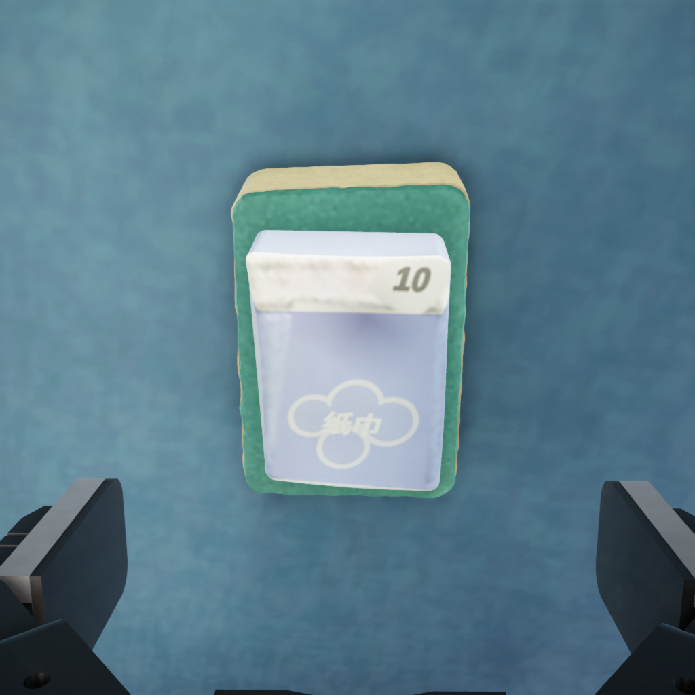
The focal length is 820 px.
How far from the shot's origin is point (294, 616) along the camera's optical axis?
0.328 metres

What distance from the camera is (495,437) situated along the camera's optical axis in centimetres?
29.1

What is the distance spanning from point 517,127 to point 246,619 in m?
0.214

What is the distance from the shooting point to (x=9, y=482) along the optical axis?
0.302 metres

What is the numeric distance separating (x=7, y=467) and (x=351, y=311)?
161mm

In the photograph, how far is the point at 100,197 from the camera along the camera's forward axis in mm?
256

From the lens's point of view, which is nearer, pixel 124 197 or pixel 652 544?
pixel 652 544

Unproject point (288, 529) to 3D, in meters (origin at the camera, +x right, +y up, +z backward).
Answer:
(-0.022, -0.069, -0.310)

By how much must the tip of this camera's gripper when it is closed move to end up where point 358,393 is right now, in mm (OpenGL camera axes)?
(1, 19, -71)

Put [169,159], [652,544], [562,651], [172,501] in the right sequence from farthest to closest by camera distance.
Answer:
[562,651], [172,501], [169,159], [652,544]

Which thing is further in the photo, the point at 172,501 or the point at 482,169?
the point at 172,501

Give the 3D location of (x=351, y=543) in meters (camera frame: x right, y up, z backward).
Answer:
(0.001, -0.075, -0.312)

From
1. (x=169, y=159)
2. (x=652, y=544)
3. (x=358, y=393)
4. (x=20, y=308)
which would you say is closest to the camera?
(x=652, y=544)

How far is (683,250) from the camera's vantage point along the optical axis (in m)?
0.261

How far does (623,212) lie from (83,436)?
19.9 cm

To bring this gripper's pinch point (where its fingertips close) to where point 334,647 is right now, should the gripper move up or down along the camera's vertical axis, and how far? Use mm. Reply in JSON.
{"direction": "down", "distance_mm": 91}

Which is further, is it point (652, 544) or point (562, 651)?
point (562, 651)

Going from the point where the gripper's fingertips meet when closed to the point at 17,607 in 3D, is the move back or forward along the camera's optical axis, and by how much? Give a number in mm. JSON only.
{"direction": "back", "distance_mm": 53}

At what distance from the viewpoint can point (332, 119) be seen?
24.5 centimetres

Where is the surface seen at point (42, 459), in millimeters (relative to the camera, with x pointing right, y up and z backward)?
(-111, -41, -298)

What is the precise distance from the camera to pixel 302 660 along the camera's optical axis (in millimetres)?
338

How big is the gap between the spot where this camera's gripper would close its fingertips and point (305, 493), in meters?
0.113

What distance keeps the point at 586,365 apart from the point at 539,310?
0.088ft

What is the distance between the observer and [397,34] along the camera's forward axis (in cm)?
23.5

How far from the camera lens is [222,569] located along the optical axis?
318mm

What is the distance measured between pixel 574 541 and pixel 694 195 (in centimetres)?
13.5

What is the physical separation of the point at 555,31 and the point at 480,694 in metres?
0.200
